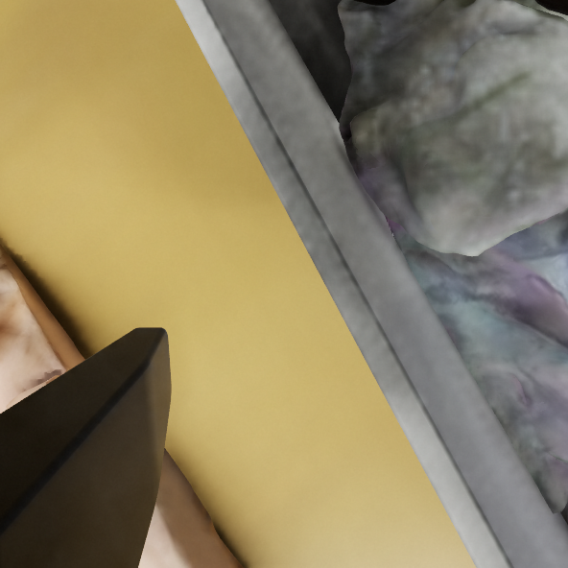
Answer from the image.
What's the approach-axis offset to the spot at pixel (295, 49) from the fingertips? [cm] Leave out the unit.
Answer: 23.5
